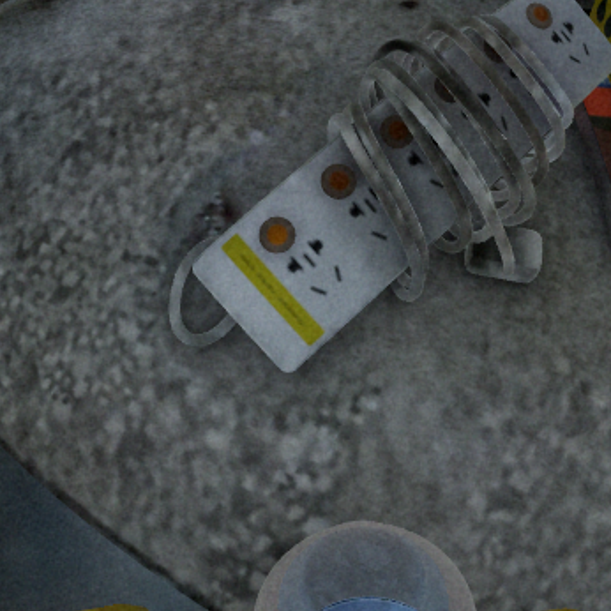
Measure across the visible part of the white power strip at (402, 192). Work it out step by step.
Physical size ≈ 13.8 cm
Opposite edges: (328, 123), (494, 276)
Size in the image = sqrt((494 - 328)^2 + (276 - 123)^2) = 226 px
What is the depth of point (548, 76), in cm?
30.0
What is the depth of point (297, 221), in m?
0.29
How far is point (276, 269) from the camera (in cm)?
28.4
